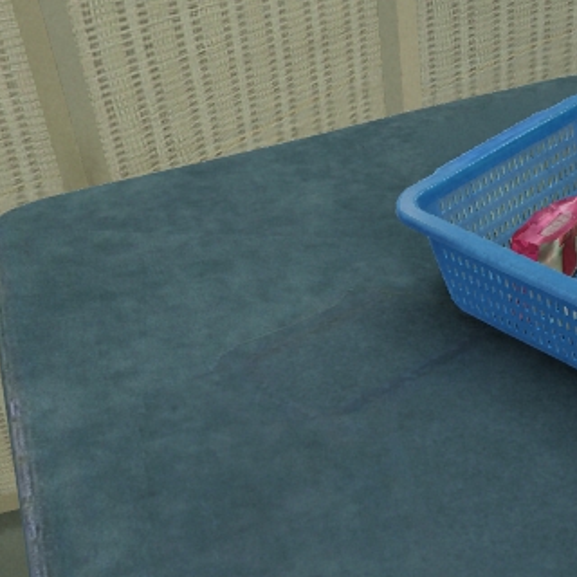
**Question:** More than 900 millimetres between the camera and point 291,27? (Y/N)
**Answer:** Y

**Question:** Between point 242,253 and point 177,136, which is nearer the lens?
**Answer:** Point 242,253 sits closer.

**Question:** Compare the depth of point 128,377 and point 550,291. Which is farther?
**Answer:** Point 128,377 lies farther out.

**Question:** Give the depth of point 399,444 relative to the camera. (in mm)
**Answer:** 816 millimetres, roughly.

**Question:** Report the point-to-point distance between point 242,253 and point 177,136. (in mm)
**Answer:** I get 570 millimetres.

